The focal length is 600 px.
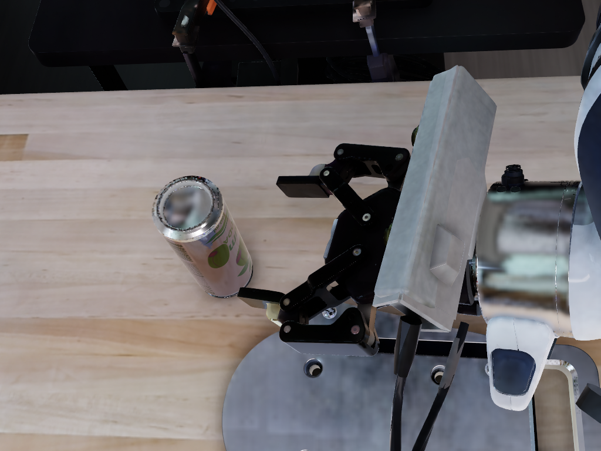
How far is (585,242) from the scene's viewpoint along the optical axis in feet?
0.954

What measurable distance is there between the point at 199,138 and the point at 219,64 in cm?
11.4

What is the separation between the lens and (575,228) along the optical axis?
0.970 ft

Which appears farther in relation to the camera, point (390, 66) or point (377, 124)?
point (390, 66)

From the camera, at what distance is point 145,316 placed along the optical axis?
0.539 m

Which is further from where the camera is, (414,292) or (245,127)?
(245,127)

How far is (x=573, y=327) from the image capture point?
0.306m

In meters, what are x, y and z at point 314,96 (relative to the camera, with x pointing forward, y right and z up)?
(0.626, 0.014, 0.135)

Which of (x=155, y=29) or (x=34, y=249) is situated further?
(x=155, y=29)

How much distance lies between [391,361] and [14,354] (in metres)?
0.336

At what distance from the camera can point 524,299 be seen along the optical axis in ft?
1.014

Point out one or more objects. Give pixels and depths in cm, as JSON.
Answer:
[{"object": "slim drink can", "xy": [179, 221], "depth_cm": 43.2}]

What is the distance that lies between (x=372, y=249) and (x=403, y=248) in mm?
117

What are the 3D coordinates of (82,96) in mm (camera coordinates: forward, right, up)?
(659, -241, 142)

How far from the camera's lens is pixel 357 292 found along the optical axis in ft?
1.225

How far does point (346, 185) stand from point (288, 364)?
0.162 m

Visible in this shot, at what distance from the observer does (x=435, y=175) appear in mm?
277

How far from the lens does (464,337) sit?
341 millimetres
